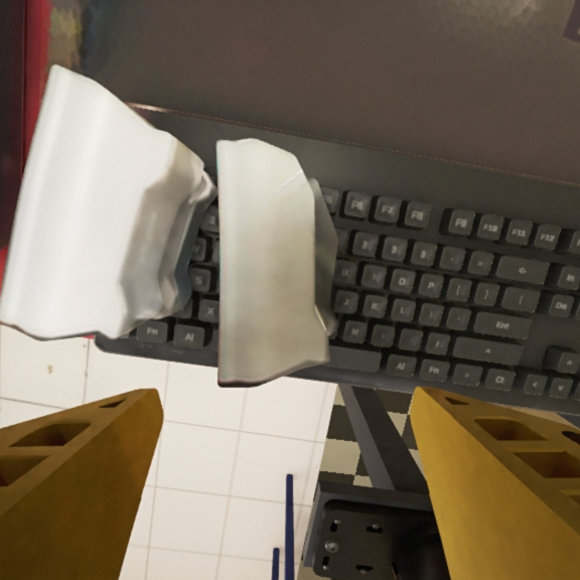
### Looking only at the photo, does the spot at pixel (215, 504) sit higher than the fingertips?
no

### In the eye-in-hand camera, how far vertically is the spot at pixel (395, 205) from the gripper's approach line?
43 mm up

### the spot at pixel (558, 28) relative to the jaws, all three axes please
178 mm right, then 147 mm up, then 172 mm forward

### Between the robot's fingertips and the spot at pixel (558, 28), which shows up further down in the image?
the robot's fingertips

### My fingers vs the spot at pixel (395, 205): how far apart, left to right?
65 mm right

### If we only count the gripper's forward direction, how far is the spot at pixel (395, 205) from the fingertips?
113 mm

